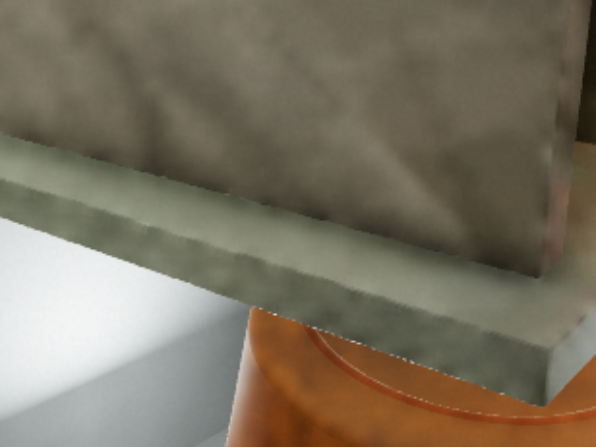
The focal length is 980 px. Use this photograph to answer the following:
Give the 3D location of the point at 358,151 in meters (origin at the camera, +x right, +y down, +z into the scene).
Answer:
(0.005, -0.006, 0.086)

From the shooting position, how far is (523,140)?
76 millimetres

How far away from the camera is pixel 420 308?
7.5cm

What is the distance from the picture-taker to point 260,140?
0.302 ft

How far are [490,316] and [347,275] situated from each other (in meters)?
0.01

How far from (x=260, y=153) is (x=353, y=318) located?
0.02 m

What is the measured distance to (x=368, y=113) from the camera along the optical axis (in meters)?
0.08

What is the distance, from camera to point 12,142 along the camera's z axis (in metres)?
0.11

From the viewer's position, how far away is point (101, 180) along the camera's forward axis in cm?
10.1

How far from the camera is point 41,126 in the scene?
0.11m

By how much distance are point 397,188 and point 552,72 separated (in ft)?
0.06

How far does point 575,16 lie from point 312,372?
5.5 centimetres

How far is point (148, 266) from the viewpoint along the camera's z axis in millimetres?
92

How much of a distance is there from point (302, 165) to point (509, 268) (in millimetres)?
21

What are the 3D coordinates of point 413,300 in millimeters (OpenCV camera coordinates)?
(9, 6, 76)

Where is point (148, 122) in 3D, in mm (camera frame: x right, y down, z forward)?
(-16, -10, 101)

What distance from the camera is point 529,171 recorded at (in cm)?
7.7

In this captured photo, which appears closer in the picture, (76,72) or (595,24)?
(595,24)

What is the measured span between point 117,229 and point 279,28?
0.03m
